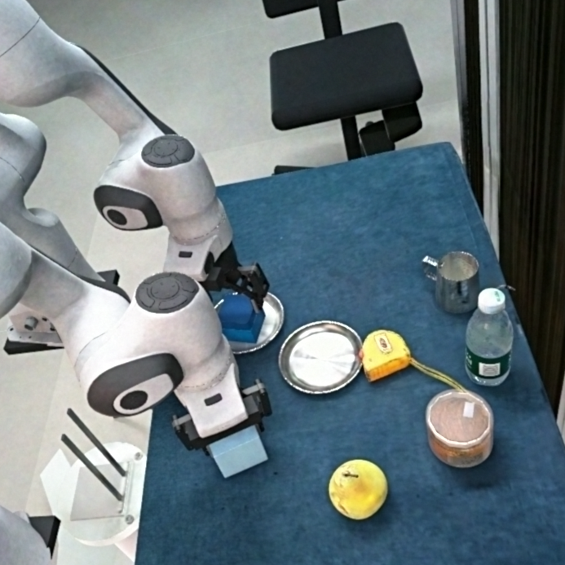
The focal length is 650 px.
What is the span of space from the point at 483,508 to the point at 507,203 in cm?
69.9

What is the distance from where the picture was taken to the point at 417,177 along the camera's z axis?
1299 mm

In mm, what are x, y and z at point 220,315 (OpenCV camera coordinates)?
(-106, 55, 1095)

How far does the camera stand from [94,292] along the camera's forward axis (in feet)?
2.523

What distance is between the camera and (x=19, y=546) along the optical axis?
0.872 m

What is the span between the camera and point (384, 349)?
1012 mm

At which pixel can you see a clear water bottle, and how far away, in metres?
[480,368], 0.941 metres

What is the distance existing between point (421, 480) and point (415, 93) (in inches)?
49.03

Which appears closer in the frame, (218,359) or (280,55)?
(218,359)

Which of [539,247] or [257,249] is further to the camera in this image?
[257,249]

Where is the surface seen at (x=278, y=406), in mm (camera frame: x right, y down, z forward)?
(-7, 194, 1025)

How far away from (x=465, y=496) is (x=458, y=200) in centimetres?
56.5

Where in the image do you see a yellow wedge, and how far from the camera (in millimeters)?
(386, 351), 1008 millimeters

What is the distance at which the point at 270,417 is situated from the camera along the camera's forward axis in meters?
1.016

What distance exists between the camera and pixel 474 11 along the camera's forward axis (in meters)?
1.363

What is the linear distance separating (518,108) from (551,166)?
0.524 feet

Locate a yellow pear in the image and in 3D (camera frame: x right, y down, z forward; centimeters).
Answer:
(355, 492), at (9.2, 26.7, 84.3)

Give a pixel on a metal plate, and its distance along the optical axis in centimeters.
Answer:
(337, 363), 105.2 centimeters

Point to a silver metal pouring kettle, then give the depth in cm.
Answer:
(460, 297), 104.1 cm

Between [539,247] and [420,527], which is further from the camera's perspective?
[539,247]

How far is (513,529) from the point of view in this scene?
2.760ft

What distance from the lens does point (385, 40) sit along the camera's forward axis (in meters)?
2.010

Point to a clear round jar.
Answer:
[470,456]
